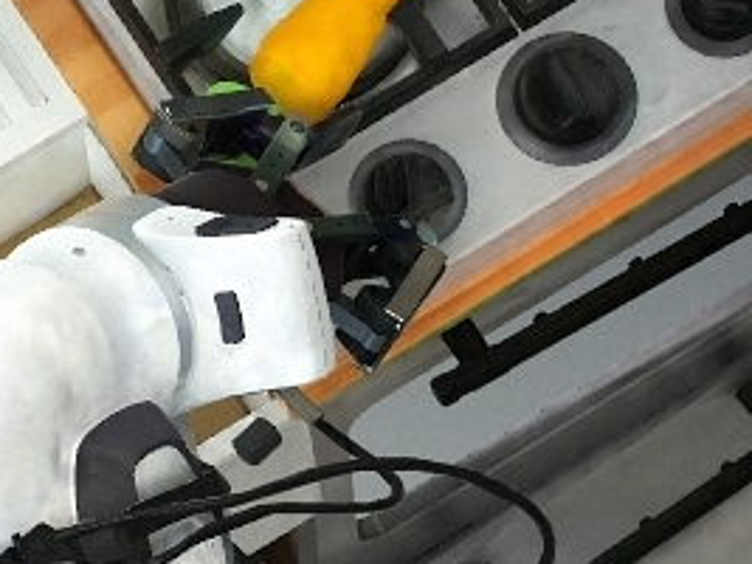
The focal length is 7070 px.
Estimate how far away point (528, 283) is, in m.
3.072
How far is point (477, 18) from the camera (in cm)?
300.8
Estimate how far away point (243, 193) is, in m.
2.828
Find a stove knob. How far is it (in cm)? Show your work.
Pixel: (578, 83)
Opposite edges: (513, 95), (619, 95)
Apparent size = 619 − 513 = 106 px
True size ≈ 4.5 cm
Depth = focal length × true size / apparent size = 7070 × 4.5 / 106 = 300.1 cm
